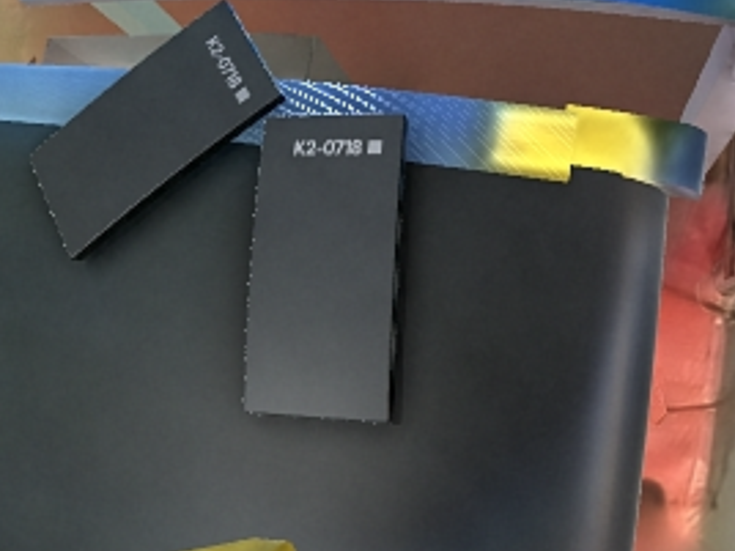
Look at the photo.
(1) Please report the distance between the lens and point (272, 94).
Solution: 22.9 cm
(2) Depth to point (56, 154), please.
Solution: 24.9 cm
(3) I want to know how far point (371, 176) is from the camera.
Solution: 21.8 cm
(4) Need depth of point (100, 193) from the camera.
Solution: 24.1 cm
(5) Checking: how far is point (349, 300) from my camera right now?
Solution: 21.4 cm
